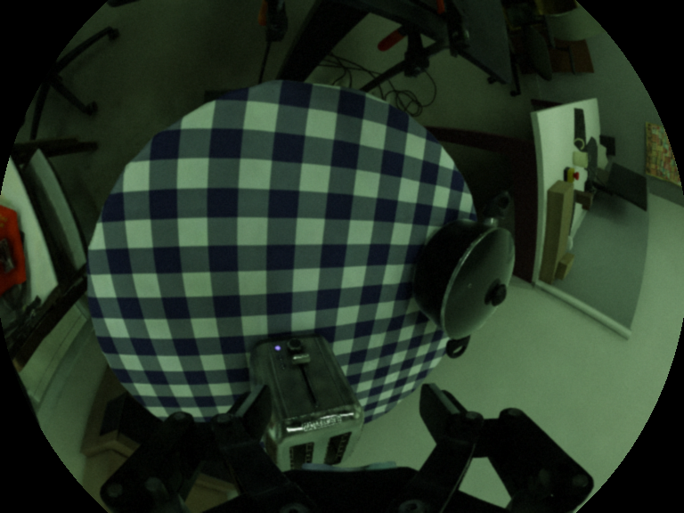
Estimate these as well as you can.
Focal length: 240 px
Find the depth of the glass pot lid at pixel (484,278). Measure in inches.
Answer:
14.7 in
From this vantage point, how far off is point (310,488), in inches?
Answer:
1.8 in
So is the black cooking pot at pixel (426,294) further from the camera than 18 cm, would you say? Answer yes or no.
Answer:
yes
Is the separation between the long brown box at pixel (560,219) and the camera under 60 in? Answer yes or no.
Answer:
yes
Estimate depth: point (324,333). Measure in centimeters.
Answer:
43.7 cm
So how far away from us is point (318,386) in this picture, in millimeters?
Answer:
308 mm
